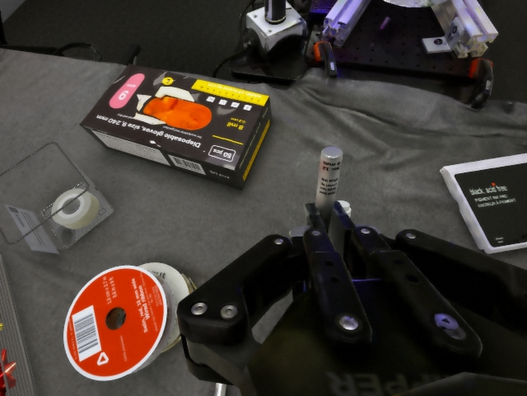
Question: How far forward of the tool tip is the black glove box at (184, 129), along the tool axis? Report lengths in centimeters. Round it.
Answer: 21cm

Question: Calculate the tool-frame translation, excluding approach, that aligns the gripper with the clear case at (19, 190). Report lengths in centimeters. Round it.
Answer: Left 36cm / down 4cm

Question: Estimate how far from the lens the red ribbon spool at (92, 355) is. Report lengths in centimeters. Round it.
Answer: 24cm

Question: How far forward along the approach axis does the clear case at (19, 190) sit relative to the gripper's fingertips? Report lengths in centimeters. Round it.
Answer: 17cm

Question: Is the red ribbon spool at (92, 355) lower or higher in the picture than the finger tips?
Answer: Lower

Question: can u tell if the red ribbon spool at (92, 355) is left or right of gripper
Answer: Left

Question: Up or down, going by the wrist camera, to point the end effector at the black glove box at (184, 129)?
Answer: Up

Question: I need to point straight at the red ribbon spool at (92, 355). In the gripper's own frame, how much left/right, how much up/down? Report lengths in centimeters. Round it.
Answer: Left 19cm / down 15cm

